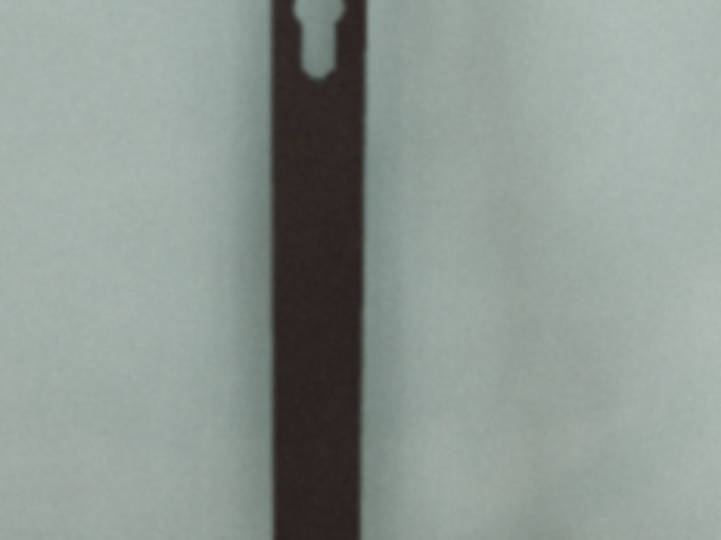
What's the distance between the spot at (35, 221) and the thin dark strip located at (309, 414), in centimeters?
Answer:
Looks like 2.1 cm.
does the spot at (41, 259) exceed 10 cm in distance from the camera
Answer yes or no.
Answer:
Yes.
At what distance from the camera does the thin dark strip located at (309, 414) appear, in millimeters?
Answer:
About 143 mm.
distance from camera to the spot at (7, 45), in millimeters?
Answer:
The depth is 140 mm.
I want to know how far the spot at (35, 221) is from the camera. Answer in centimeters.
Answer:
Close to 14.5 cm.
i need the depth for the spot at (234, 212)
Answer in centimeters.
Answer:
Its depth is about 14.5 cm.
